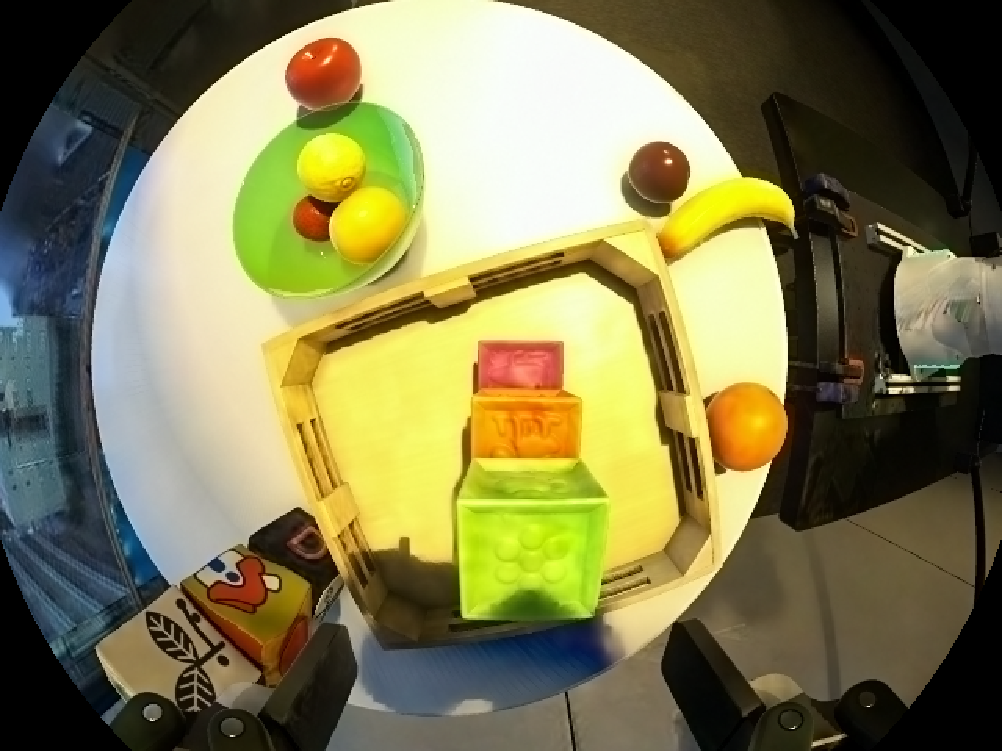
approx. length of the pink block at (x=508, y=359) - 5.3cm
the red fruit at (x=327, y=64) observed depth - 20.9cm
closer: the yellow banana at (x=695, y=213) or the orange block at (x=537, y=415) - the orange block
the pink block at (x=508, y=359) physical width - 3.0cm
